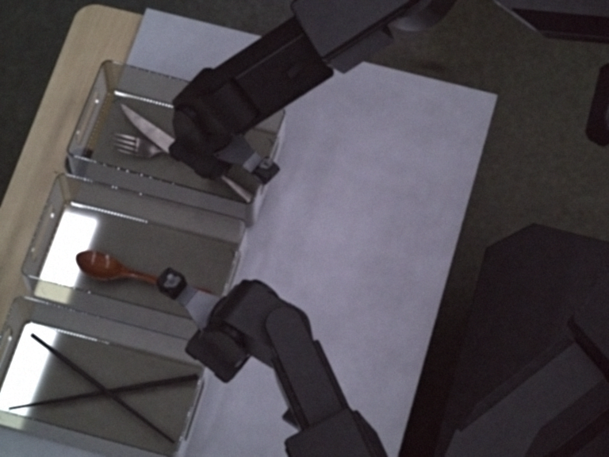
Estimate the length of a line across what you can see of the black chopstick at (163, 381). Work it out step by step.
Physical size ≈ 11.1 cm
Edge pixels: (110, 391), (197, 376)
Size in the image = √((197 − 110)² + (391 − 376)²) = 88 px
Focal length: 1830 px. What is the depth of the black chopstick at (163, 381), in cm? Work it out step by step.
Distance = focal length × physical size ÷ size in the image = 1830 × 11.1 ÷ 88 = 230.8 cm
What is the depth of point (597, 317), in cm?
185.7
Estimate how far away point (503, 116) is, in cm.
321.7
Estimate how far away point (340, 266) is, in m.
2.397
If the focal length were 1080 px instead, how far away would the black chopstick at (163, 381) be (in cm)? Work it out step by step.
Distance = focal length × physical size ÷ size in the image = 1080 × 11.1 ÷ 88 = 136.2 cm
